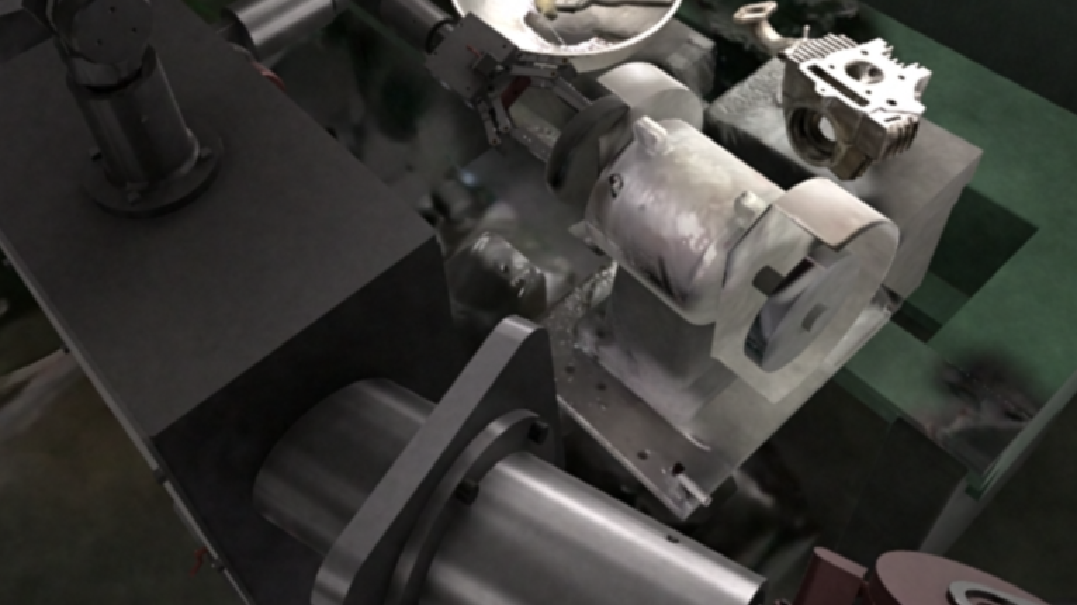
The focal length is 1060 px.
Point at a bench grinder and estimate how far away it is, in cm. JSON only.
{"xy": [672, 311], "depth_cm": 102.1}
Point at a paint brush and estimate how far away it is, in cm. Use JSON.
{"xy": [582, 0], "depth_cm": 148.0}
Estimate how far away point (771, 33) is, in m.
1.25
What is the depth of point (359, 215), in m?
0.52
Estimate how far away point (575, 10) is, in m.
1.48
